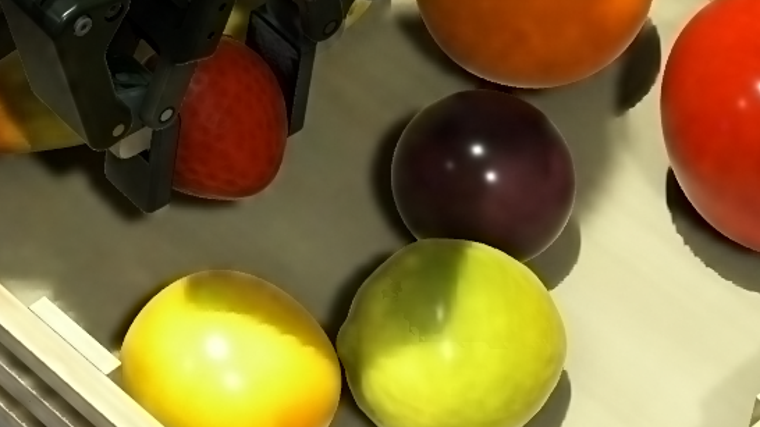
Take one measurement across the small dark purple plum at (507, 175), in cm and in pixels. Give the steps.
Real size ≈ 5.2 cm
Edges: (394, 151), (576, 191)
Size in the image = sqrt((576 - 394)^2 + (191 - 151)^2) = 186 px
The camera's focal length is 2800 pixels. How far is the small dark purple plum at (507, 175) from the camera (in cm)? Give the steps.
Depth = focal length * real size / size in the image = 2800 * 5.2 / 186 = 78.3 cm
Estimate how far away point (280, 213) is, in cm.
81.7
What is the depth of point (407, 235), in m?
0.81
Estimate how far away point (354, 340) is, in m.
0.74
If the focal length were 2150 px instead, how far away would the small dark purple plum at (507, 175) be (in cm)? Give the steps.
Depth = focal length * real size / size in the image = 2150 * 5.2 / 186 = 60.1 cm
